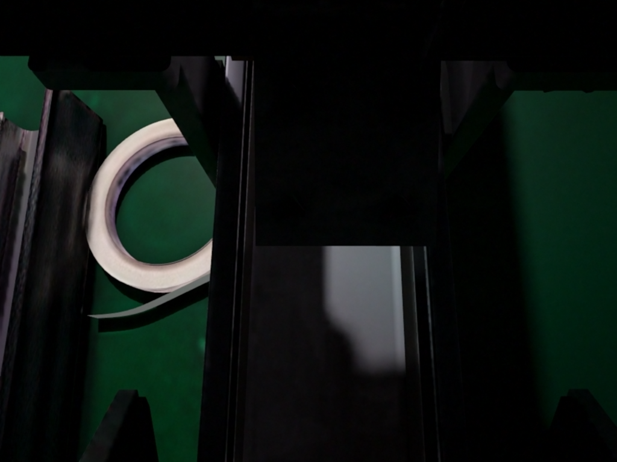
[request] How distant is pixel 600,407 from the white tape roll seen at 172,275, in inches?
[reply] 8 in
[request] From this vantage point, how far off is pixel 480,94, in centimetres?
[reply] 11 cm
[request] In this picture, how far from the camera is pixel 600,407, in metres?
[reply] 0.10 m
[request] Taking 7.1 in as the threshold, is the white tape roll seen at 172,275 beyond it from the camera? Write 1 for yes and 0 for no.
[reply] 1
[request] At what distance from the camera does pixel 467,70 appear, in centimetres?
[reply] 12 cm
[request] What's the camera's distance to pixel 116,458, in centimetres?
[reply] 9 cm
